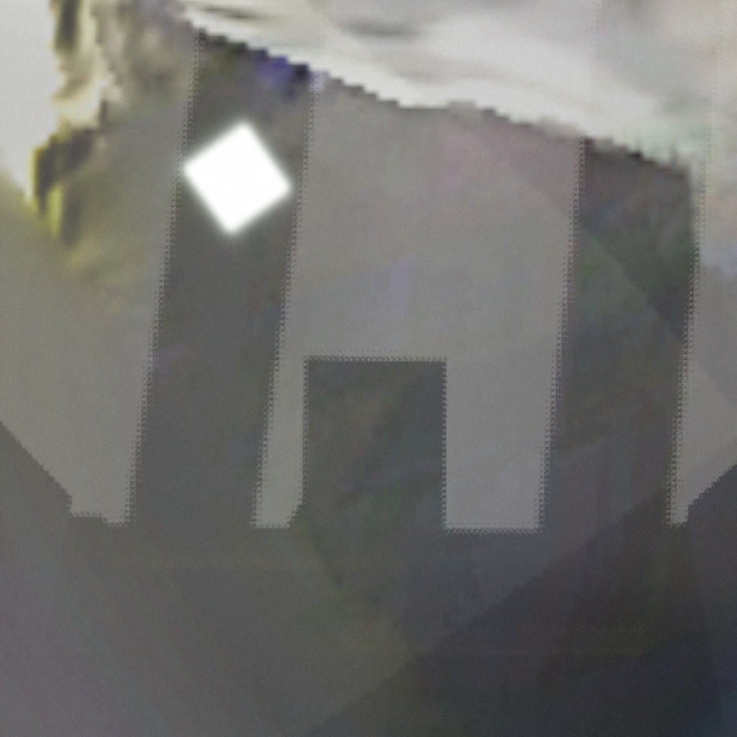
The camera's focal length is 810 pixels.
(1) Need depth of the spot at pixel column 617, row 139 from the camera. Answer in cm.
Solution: 6.9 centimeters
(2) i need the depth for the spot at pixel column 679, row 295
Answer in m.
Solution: 0.068 meters
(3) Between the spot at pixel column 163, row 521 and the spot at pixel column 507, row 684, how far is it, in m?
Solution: 0.031 meters
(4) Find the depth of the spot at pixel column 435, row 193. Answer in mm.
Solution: 69 millimeters
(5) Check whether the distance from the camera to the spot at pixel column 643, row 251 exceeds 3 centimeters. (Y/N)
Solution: Y
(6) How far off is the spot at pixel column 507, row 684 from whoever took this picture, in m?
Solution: 0.066 meters
